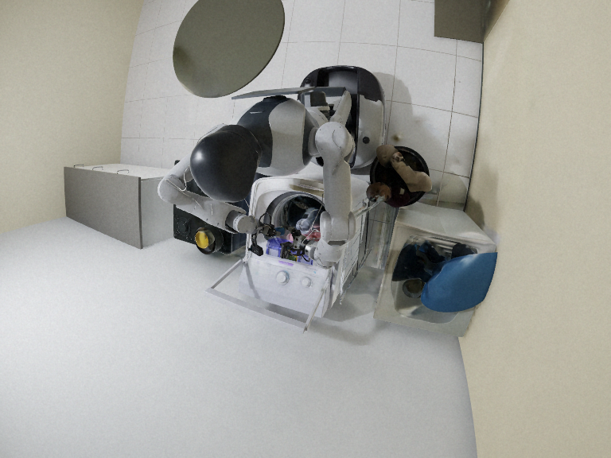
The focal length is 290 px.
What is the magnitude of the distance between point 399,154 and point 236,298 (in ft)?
3.932

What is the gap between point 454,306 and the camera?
1.214 meters

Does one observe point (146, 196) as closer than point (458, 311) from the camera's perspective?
No

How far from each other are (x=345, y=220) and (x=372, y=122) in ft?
3.545

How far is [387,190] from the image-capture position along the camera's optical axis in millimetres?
1629

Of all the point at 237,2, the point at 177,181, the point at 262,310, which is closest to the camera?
the point at 177,181

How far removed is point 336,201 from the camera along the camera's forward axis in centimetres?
89.7

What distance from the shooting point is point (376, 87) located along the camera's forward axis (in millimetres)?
1656

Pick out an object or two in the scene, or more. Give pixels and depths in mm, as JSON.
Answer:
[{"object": "tan cloth", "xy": [403, 169], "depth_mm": 1598}, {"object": "dark clothes", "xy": [417, 261], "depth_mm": 1300}]

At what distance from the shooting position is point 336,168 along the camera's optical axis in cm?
89.3

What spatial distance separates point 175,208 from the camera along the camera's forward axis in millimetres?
1875

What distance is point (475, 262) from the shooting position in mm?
1129

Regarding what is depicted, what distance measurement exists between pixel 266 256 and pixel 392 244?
66.2 cm

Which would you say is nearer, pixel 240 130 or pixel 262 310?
pixel 240 130

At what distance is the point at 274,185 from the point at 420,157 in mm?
886

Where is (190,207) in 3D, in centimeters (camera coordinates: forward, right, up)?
(104.8, -44.8, 8.5)

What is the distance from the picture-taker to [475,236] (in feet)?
4.057

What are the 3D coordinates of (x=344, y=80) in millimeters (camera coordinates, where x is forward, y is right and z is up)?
(1806, 277, 1043)
